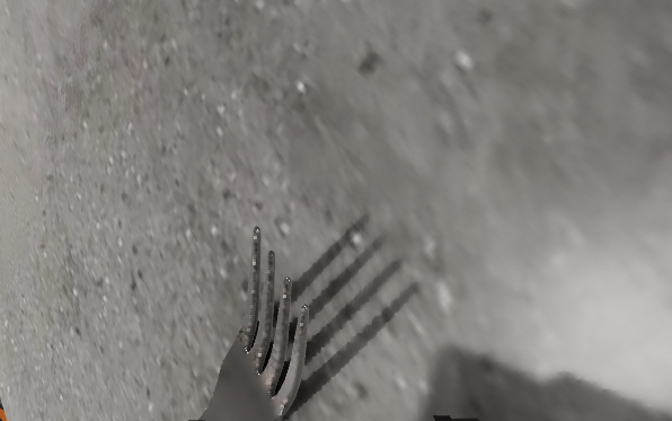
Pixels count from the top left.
Going straight from the fork @ 254,393 to the spot at pixel 364,299 covers 4.0 cm.
distance from the spot at pixel 82,129 to the spot at pixel 628,262 is roughly 18.6 cm
In camera coordinates, the spot at pixel 82,129 has a depth of 20.6 cm.
Along the optical axis, the spot at pixel 364,299 is offset behind the spot at pixel 628,262 by 2.9 cm.
The real-world distance between the spot at pixel 569,50 and the spot at pixel 32,389 is approximately 24.0 cm.
Going straight from the spot at pixel 25,287 to the spot at pixel 597,193 covers 23.5 cm.
